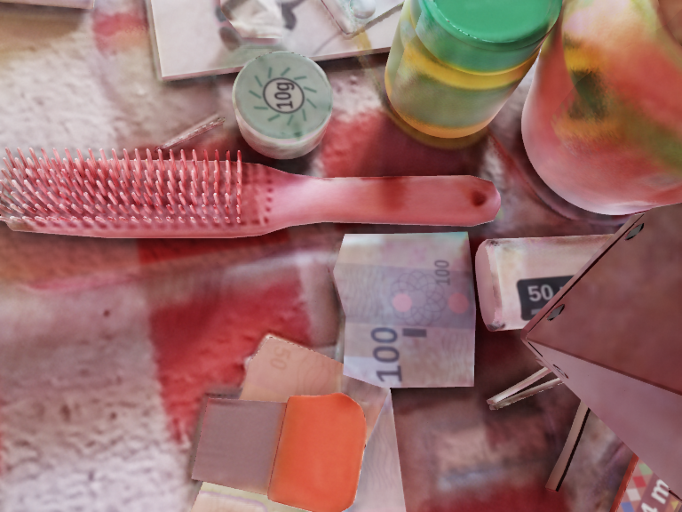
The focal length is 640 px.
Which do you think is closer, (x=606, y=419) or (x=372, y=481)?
(x=606, y=419)

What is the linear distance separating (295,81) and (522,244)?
0.432ft

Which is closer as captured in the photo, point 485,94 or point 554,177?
point 485,94

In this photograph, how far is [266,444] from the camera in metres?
0.283

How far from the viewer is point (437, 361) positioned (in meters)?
0.302

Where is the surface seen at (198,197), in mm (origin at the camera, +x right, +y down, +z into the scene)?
(-67, -28, 303)

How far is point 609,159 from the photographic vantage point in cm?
26.0

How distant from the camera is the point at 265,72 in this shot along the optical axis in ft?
1.005

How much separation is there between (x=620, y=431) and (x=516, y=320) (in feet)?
0.466

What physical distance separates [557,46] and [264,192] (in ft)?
0.473

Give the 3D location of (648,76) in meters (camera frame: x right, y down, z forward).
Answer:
(0.110, -0.064, 0.229)

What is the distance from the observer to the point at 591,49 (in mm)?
241

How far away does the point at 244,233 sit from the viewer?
30.4 cm

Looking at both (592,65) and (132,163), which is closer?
(592,65)

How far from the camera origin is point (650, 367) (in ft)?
0.305

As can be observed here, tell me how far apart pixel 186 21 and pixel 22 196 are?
0.121 meters

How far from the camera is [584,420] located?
0.294 metres

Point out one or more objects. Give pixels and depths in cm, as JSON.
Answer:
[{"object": "nail clipper", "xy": [553, 481], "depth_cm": 29.0}, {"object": "pink hairbrush", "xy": [105, 206], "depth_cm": 29.7}, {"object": "folded banknote", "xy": [411, 317], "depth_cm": 30.6}]
